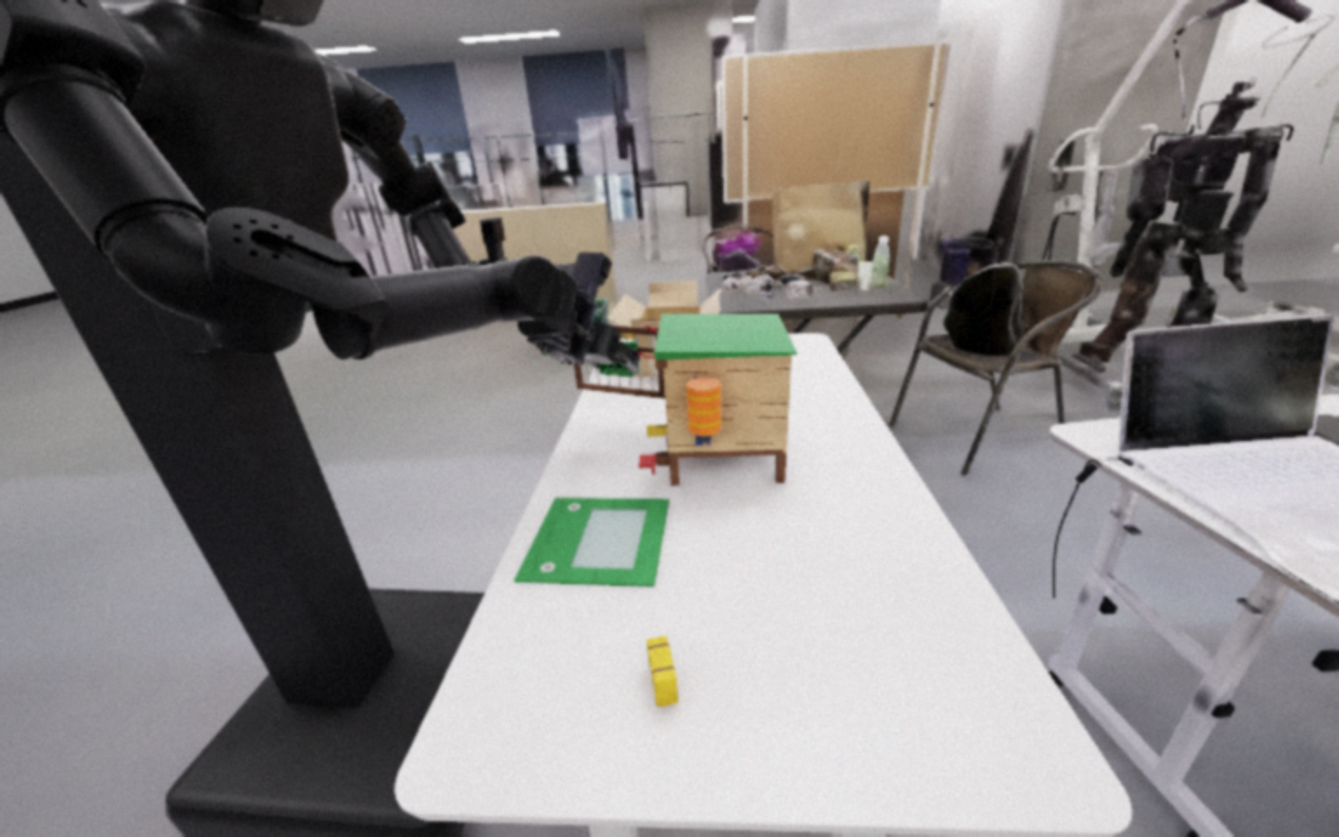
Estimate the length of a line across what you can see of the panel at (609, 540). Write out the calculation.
Real size ≈ 17.5 cm
Opposite edges: (533, 538), (662, 543)
Size in pixels = √((662 - 533)² + (543 - 538)²) = 129 px
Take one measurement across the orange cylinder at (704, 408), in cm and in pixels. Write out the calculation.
Real size ≈ 8.0 cm
Opposite edges: (704, 376), (704, 435)
Size in pixels = 435 - 376 = 59 px
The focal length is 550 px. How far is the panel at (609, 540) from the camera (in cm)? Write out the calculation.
Distance from the camera = focal length × real size / size in pixels = 550 × 17.5 / 129 = 74.6 cm
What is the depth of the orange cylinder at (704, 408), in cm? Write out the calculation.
Distance from the camera = focal length × real size / size in pixels = 550 × 8.0 / 59 = 74.6 cm
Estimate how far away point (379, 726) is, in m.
1.12
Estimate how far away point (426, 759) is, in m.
0.48
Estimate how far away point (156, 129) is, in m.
0.61
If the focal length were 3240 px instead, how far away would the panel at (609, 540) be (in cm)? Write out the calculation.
Distance from the camera = focal length × real size / size in pixels = 3240 × 17.5 / 129 = 439.5 cm
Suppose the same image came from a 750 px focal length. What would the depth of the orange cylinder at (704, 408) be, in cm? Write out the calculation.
Distance from the camera = focal length × real size / size in pixels = 750 × 8.0 / 59 = 101.7 cm
